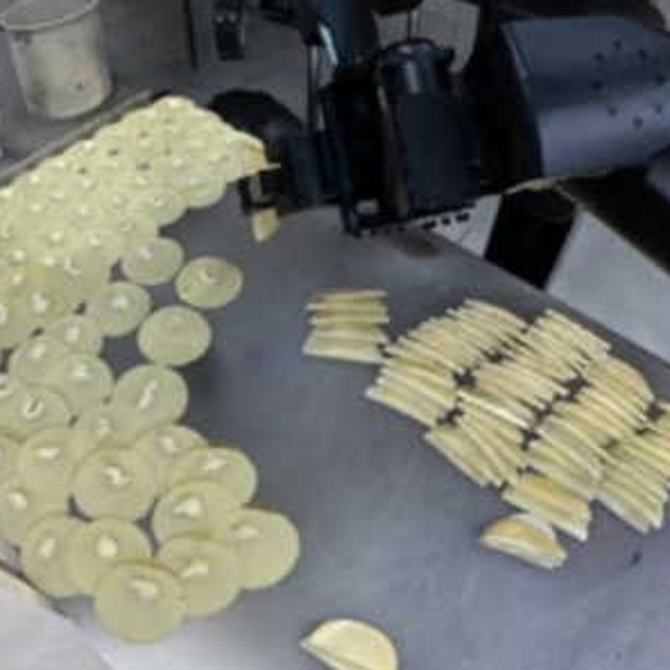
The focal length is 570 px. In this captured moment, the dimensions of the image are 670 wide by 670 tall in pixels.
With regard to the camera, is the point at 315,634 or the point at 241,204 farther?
the point at 315,634

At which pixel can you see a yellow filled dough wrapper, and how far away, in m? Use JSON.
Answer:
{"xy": [186, 329], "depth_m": 0.682}

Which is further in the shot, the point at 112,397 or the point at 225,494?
the point at 112,397

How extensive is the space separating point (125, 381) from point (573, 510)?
51.2 centimetres

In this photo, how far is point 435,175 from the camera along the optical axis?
0.284 meters

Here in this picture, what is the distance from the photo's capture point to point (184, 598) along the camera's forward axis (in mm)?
498

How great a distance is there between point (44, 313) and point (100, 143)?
0.382 meters

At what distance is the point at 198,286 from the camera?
0.724m

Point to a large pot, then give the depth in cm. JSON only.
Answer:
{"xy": [78, 57], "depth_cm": 85.5}

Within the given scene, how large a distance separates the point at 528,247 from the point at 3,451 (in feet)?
3.103

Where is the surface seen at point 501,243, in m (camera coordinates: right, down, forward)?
(0.334, -0.172, 1.101)

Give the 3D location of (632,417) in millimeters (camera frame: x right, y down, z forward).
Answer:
(346, 110, 608)

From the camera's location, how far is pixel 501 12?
0.572 m

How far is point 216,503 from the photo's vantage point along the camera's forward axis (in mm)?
558

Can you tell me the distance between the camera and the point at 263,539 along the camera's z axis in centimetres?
54.1

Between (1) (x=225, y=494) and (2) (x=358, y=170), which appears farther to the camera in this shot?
(1) (x=225, y=494)

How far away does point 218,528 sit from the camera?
542 mm

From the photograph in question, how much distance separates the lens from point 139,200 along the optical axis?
81.2 cm

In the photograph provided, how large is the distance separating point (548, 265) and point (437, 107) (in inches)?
33.86
